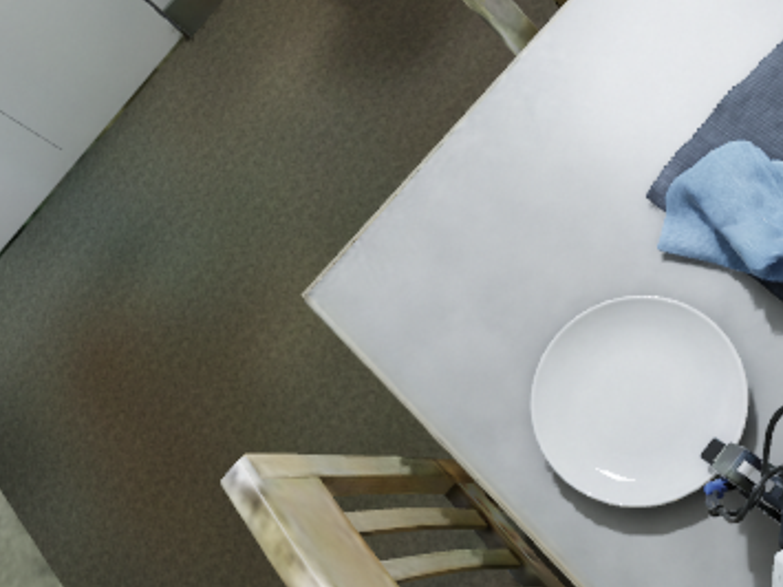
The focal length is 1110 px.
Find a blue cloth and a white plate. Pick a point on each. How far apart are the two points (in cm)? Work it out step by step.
Blue cloth: at (726, 193), depth ≈ 100.4 cm
White plate: at (645, 402), depth ≈ 101.7 cm
Offset across the image ≈ 20.3 cm
Depth offset = 101.7 - 100.4 = 1.3 cm
Total distance = sqrt(offset across the image^2 + depth offset^2) = sqrt(20.3^2 + 1.3^2) = 20.3 cm
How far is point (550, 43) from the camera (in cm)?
119.4
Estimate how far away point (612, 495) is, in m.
0.99
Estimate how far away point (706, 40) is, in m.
1.11
